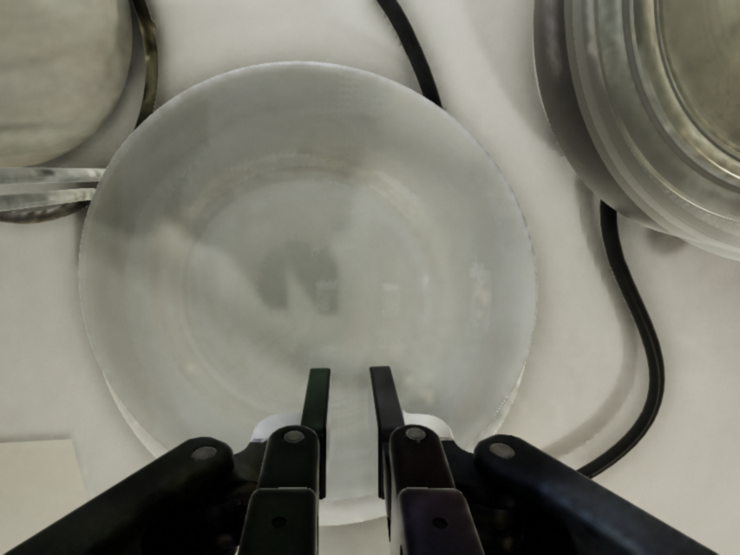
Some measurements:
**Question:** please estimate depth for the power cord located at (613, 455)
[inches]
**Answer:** 7.7 in

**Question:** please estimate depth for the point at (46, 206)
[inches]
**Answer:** 6.8 in

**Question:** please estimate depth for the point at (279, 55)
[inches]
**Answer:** 6.5 in

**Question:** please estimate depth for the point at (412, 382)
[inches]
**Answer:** 7.1 in

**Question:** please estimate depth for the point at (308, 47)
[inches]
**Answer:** 6.5 in

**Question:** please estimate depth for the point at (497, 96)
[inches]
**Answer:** 6.8 in

